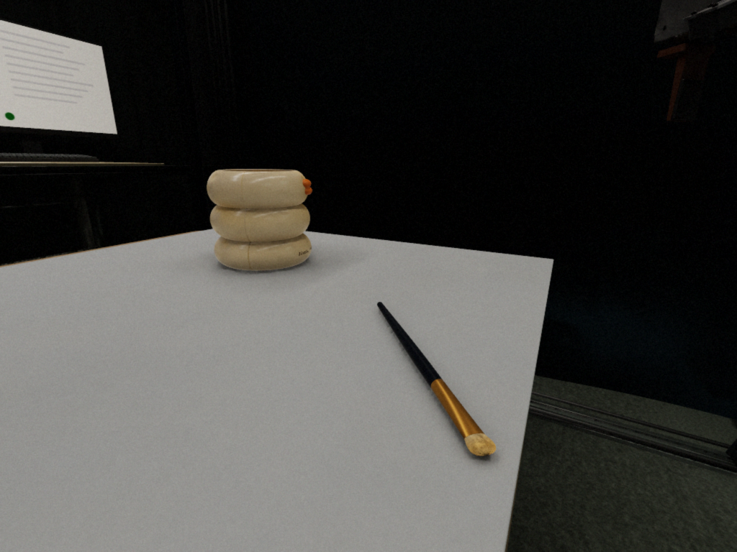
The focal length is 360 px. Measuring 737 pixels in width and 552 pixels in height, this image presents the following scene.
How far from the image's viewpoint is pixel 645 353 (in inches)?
46.08

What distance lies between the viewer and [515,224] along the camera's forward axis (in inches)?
48.23

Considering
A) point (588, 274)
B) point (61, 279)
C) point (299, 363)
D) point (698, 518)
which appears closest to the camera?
point (299, 363)

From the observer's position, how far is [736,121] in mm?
896

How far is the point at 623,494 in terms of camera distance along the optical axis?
2.817 feet

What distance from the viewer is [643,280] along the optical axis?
110.3cm

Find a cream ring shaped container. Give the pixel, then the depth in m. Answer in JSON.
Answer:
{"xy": [266, 234], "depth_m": 0.352}

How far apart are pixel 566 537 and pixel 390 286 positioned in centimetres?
79.4

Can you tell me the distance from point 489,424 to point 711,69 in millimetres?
1229

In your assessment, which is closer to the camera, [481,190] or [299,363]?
[299,363]

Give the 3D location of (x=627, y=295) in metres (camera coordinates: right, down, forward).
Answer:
(0.809, 0.062, 1.131)

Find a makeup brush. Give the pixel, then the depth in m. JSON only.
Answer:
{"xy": [420, 361], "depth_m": 0.192}

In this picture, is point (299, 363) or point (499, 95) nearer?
point (299, 363)

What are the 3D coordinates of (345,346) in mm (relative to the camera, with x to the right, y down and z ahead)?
(-14, 43, 220)

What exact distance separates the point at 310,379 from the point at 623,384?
141.4cm

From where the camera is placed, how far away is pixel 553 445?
3.299ft

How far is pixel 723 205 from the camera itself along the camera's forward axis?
95.4 centimetres

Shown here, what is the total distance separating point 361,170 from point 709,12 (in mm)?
1180

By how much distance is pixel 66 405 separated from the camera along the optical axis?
0.16m
